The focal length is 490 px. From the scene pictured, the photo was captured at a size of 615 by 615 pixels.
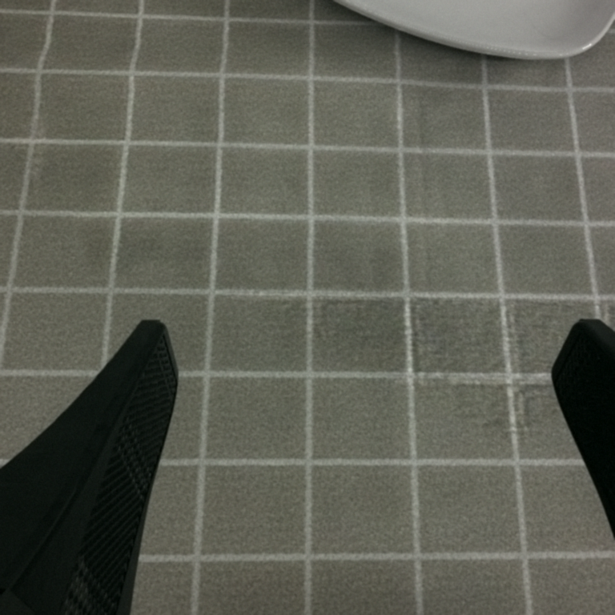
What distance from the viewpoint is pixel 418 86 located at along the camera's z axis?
26.6cm

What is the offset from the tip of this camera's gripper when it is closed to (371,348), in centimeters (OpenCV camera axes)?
(1.5, 1.0, 10.7)

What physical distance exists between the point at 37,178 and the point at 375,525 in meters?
0.231

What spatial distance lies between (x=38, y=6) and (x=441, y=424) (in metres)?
0.304

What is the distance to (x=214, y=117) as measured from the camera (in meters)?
0.258

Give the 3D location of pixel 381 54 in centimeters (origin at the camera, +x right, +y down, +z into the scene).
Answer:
(4.0, -13.7, 26.8)

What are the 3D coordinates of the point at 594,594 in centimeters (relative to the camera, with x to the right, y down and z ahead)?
(12.4, 12.4, 21.4)

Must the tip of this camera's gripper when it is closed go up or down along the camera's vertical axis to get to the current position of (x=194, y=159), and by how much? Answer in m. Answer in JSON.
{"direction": "up", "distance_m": 0.085}

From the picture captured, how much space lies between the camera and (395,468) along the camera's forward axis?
222 mm

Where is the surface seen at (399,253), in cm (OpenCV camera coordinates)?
(4.6, -2.7, 24.6)

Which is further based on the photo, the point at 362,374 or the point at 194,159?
the point at 194,159

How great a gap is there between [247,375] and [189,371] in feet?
0.089

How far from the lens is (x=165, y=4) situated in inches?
10.74

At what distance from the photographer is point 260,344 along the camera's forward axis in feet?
0.763

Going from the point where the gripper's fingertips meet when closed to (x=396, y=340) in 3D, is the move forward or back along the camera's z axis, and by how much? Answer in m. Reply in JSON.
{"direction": "forward", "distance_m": 0.109}

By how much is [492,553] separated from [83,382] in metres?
0.197

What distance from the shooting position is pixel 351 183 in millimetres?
253

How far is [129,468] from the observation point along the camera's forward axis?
3.99 inches

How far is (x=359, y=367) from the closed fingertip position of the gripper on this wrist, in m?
0.107

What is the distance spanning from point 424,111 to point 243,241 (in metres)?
0.120

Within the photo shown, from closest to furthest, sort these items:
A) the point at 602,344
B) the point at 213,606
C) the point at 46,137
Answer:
the point at 602,344 < the point at 213,606 < the point at 46,137

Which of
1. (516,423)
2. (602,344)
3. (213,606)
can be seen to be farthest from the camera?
(516,423)

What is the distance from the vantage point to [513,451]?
0.741 ft

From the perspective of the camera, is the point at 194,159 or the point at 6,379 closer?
the point at 6,379

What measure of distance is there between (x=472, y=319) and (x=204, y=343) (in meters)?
0.129

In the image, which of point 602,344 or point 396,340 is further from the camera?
point 396,340

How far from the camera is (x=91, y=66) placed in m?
0.259
